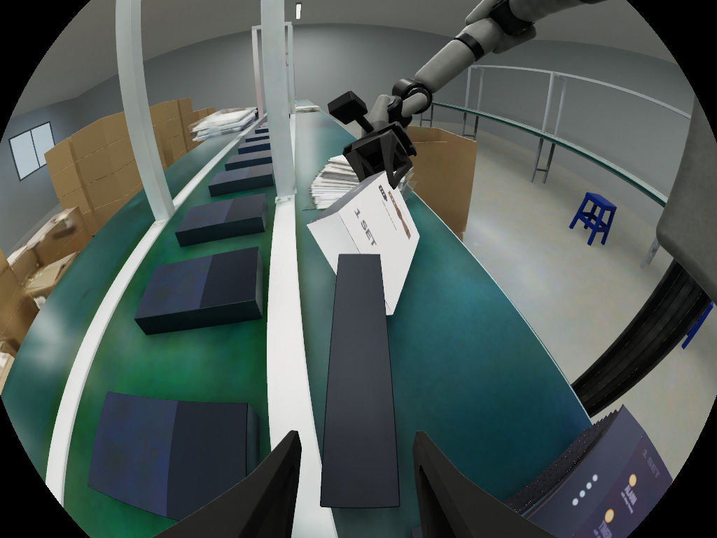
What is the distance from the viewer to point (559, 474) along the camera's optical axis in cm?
9.8

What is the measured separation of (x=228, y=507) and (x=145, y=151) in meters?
0.624

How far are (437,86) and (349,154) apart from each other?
229mm

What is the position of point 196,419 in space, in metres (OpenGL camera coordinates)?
(-0.133, -0.124, -0.161)

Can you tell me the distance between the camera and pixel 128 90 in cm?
29.1

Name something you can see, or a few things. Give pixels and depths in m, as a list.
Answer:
- dark navy box (227, 212): 0.438 m
- grey post (142, 122): 0.348 m
- black box (356, 433): 0.102 m

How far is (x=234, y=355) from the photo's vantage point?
25.0 cm

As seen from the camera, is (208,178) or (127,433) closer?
(127,433)

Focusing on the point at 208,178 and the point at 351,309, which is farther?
the point at 208,178

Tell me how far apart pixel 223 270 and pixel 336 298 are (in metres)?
0.214

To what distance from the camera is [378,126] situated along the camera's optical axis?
1.223 ft

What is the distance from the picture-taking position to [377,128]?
1.212 ft

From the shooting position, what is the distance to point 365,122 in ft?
1.159

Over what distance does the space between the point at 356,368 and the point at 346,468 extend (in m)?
0.052

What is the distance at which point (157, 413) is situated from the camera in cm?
15.7

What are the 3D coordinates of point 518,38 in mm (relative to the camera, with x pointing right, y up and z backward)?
(296, 427, -283)

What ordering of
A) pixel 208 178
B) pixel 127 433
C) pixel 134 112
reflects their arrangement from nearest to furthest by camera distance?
pixel 127 433, pixel 134 112, pixel 208 178

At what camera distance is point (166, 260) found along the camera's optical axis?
0.379m
